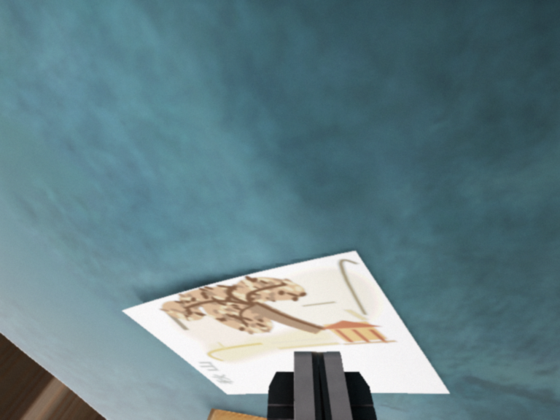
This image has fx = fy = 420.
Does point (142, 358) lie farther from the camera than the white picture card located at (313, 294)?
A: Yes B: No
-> A
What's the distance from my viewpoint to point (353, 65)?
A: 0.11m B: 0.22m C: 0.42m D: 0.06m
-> A
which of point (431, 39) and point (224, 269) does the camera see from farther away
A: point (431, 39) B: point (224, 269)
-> B
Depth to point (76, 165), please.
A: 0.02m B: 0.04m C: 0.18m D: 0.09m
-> C
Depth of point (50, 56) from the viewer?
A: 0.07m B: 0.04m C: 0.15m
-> C
